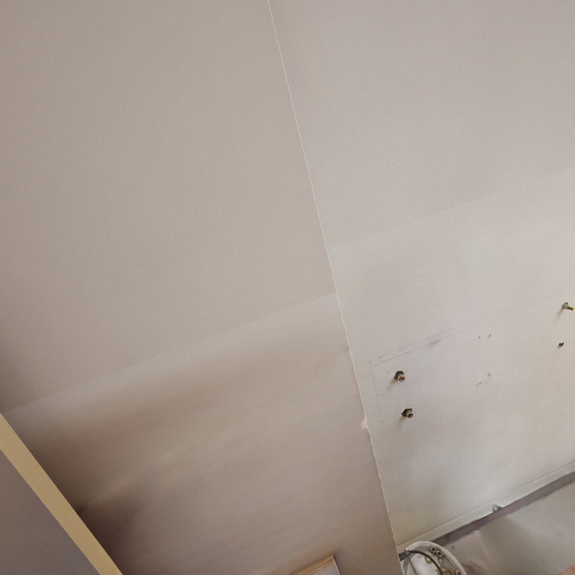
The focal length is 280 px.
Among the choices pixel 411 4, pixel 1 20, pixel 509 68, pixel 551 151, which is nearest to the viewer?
pixel 1 20

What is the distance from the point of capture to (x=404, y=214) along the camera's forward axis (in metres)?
0.581

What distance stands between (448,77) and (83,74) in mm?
583

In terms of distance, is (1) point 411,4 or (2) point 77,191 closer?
(2) point 77,191

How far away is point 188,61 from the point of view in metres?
0.265

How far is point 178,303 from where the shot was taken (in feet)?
1.089

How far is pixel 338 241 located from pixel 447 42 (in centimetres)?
39.5

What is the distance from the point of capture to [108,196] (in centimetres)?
28.3

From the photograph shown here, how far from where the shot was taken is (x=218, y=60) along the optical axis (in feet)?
0.887

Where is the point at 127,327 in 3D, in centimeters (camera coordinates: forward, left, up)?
(32.7, 18.7, -4.7)

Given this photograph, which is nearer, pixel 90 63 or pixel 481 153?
pixel 90 63

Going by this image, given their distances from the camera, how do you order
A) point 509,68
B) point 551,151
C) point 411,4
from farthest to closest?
point 551,151 > point 509,68 > point 411,4

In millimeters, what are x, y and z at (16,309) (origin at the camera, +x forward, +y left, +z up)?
(295, 287, -23)

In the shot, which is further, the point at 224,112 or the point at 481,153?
the point at 481,153

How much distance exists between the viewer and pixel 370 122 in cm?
51.2

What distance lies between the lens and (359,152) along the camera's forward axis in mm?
524

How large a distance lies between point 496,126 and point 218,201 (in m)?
0.609

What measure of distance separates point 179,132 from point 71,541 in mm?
453

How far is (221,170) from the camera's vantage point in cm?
30.0

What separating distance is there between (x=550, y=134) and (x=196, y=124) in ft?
2.443

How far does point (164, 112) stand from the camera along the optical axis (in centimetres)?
27.3

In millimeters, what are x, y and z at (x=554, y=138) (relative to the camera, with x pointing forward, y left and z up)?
(603, -575, 321)

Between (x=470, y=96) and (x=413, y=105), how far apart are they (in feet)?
0.397
